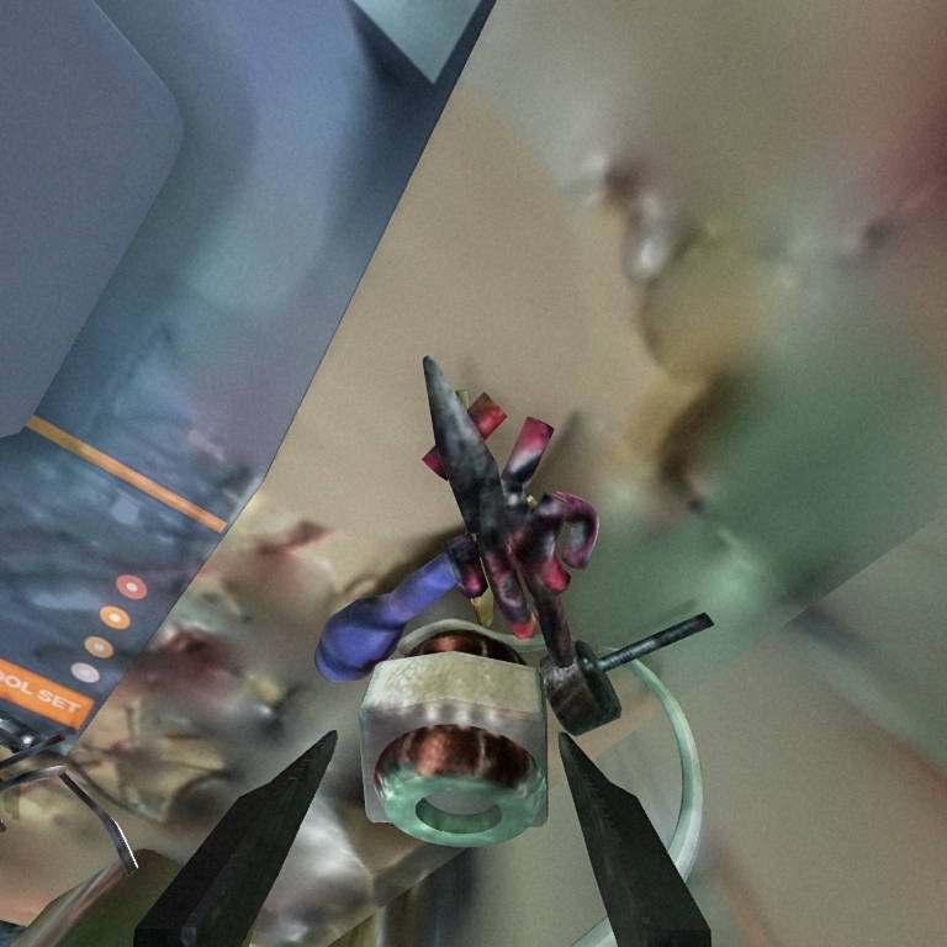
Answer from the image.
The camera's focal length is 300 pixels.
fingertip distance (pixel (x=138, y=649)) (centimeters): 18.8
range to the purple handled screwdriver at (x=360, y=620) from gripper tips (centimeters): 5.8
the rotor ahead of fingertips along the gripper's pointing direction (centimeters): 1.8
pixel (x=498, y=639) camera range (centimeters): 14.9
